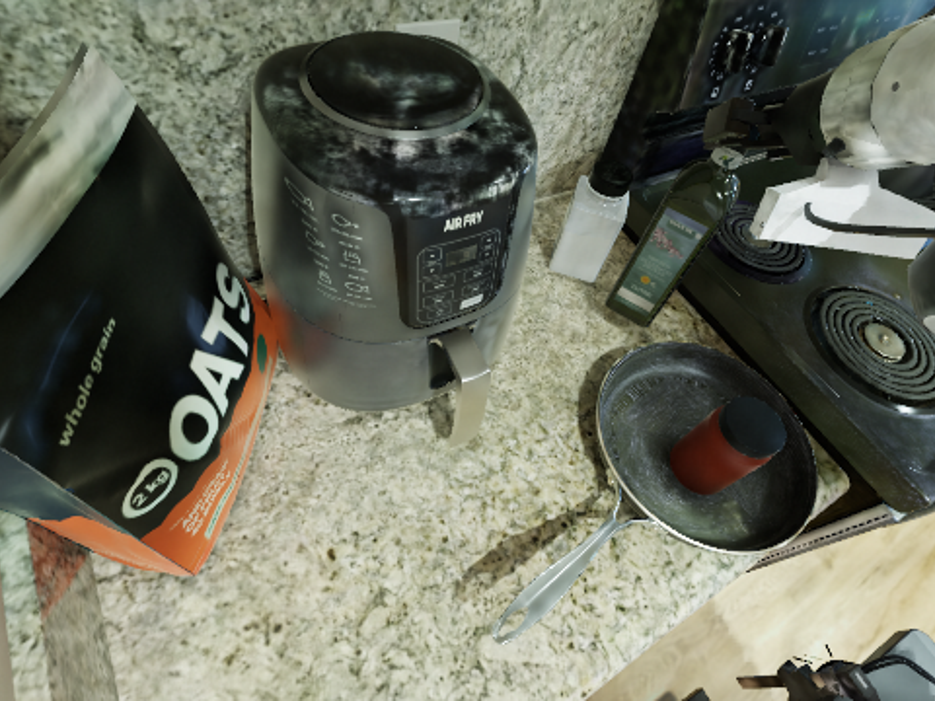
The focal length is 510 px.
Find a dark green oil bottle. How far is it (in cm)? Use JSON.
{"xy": [715, 189], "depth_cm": 56.3}
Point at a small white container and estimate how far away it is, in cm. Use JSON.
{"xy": [587, 215], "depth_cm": 67.9}
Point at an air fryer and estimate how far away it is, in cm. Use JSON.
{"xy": [406, 365], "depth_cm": 49.3}
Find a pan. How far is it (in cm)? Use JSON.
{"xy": [628, 425], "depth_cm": 64.5}
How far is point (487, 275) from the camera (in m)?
0.44
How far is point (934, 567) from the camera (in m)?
1.63
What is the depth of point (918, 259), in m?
0.33
